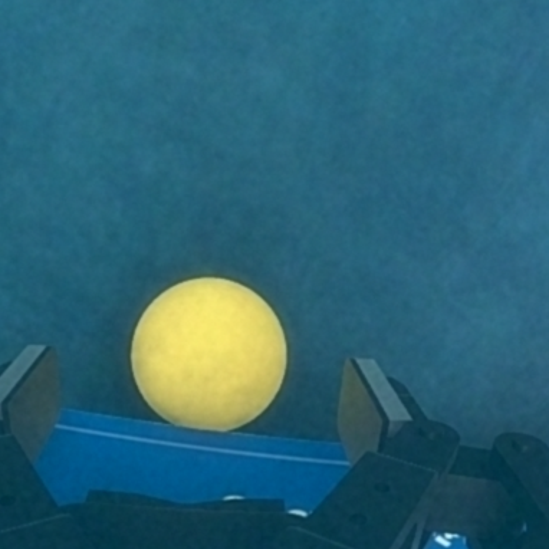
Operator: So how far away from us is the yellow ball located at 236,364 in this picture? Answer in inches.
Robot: About 6.2 inches from the camera.
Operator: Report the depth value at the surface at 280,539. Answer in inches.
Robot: That's 2.4 inches.
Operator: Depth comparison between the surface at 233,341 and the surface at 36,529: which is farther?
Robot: The surface at 233,341 is the farther one.
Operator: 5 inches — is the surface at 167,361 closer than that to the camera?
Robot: no
